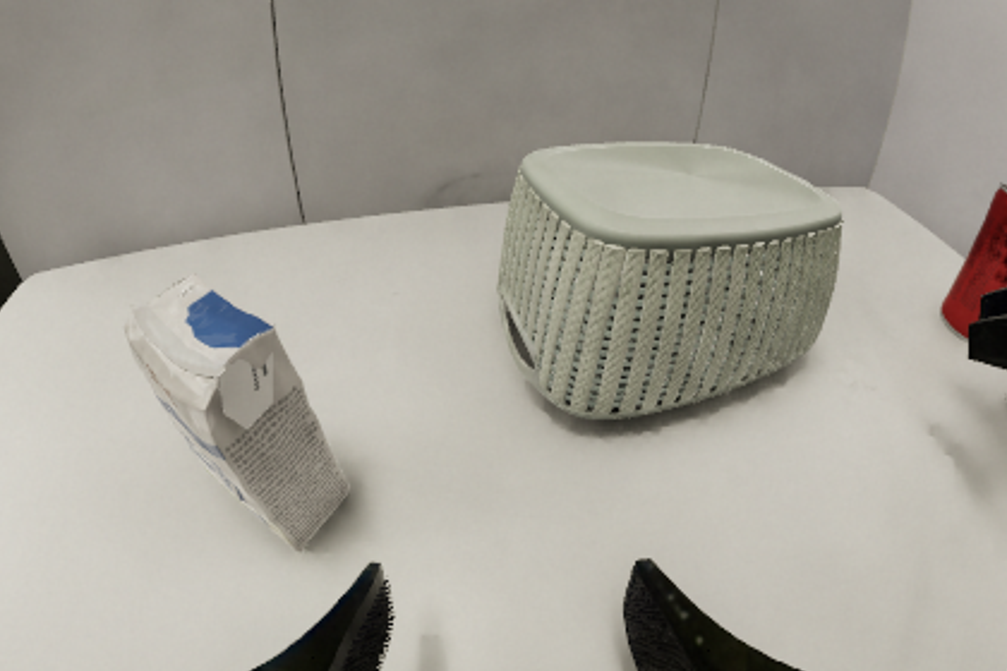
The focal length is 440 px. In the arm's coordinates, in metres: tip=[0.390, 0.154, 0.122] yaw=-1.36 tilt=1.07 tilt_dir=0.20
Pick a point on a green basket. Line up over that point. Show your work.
Green basket: at (638, 195)
Going straight down, the gripper lands at: (505, 620)
Error right in the picture ≈ 0.063 m
Error up in the picture ≈ 0.152 m
Picture right, in the arm's axes = (cos(yaw), sin(yaw)) = (cos(-1.36), sin(-1.36)) = (0.209, -0.978)
Picture up, in the arm's axes = (-sin(yaw), cos(yaw)) = (0.978, 0.209)
Move = error right · picture right + error up · picture up = 0.063 · (0.209, -0.978) + 0.152 · (0.978, 0.209) = (0.162, -0.030) m
Target = tip + move = (0.390, 0.154) + (0.162, -0.030) = (0.552, 0.124) m
Length of the move = √(0.162² + (-0.030)²) = 0.165 m
Lined up before the move (within 0.02 m)? 0.165 ≥ 0.02, so no
